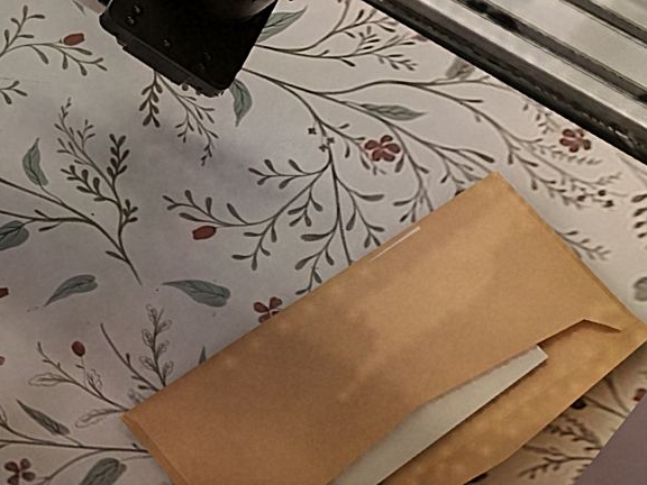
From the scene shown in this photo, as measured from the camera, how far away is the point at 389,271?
5.152ft

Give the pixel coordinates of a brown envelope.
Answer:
(381, 359)

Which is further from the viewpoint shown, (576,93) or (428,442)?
(576,93)

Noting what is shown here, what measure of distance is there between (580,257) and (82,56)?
270 mm

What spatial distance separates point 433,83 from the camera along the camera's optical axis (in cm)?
163.3

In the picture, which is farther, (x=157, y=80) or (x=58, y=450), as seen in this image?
(x=157, y=80)

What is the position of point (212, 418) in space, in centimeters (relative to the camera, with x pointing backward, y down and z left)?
(-153.2, 8.0, 5.1)

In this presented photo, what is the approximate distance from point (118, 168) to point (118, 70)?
0.058 m

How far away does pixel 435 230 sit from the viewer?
5.188 ft

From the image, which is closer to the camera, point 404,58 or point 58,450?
point 58,450

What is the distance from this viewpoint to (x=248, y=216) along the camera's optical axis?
159.7cm

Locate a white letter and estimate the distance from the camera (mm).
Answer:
(394, 453), 1520 mm

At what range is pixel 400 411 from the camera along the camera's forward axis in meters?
1.529

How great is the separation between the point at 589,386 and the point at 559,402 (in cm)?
1.5

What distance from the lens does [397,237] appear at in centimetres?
158.4

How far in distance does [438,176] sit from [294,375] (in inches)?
5.15

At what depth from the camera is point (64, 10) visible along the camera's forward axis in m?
1.667

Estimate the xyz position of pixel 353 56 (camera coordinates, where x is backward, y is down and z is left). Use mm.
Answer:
(-1644, -91, -15)

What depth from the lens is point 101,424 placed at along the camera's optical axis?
154.0 cm
